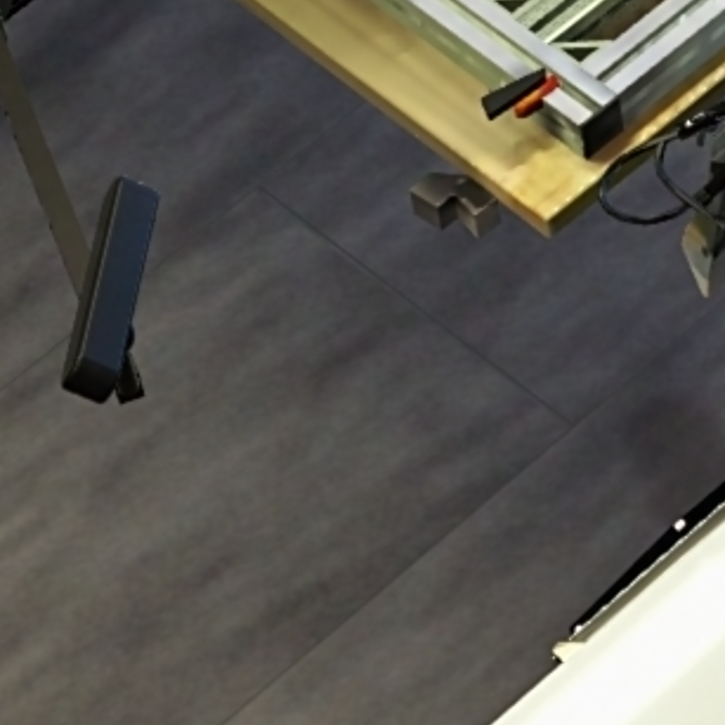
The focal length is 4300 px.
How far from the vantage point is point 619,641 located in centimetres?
282.9

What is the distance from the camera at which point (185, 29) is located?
174.63 inches

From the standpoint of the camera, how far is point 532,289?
13.612ft

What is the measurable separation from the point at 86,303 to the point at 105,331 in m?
0.028

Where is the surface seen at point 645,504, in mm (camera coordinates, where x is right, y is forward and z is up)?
(262, 3970, -131)

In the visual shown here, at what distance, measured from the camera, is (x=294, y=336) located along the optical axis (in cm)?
416.1

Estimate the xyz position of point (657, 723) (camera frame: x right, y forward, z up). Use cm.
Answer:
(19.1, 278.5, -23.4)

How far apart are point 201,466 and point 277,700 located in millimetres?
284

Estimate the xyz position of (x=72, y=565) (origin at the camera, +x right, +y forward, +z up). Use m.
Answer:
(-0.272, 4.034, -0.190)

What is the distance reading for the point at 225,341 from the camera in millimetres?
4171

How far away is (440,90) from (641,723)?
69.1 centimetres

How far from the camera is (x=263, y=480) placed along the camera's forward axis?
4.059m

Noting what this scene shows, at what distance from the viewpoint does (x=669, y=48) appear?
3243 millimetres

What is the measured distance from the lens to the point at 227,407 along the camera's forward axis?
162.21 inches

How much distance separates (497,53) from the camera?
10.711ft
